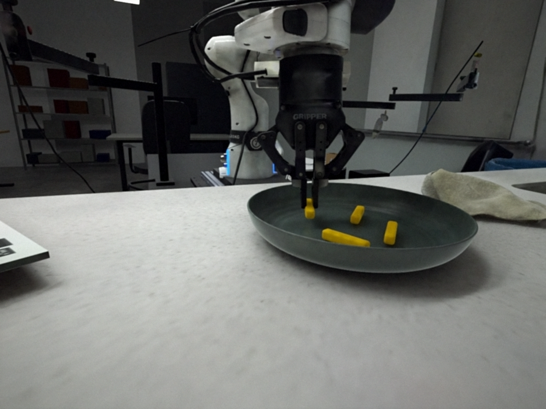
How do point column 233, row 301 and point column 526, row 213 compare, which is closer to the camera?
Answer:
The closer one is point column 233, row 301.
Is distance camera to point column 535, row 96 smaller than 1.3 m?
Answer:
nope
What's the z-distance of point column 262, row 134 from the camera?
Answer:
It's about 0.361 m away.
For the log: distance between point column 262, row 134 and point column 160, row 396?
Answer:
0.280 m or so.
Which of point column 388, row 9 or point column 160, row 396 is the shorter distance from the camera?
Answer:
The nearer one is point column 160, row 396.
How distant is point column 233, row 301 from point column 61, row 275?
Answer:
Around 0.155 m, point to point.
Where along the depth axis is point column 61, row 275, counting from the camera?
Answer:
Roughly 0.258 m.
